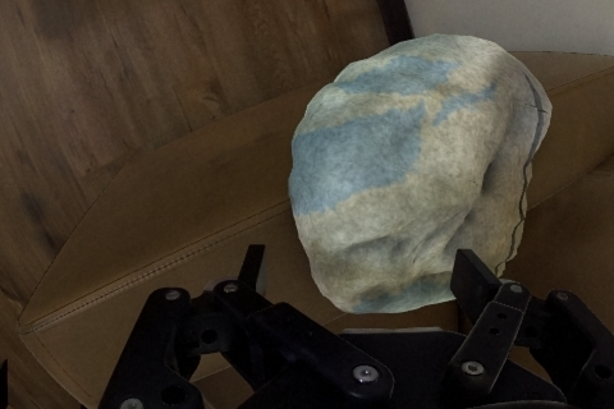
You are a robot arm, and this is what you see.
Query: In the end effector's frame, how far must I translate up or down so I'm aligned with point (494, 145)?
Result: 2.1 in up
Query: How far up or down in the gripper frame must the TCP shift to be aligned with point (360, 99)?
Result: 2.8 in up
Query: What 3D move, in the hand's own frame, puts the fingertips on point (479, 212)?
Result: 2.6 in to the right, 0.6 in up, 0.5 in forward
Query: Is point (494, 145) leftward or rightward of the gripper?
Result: right
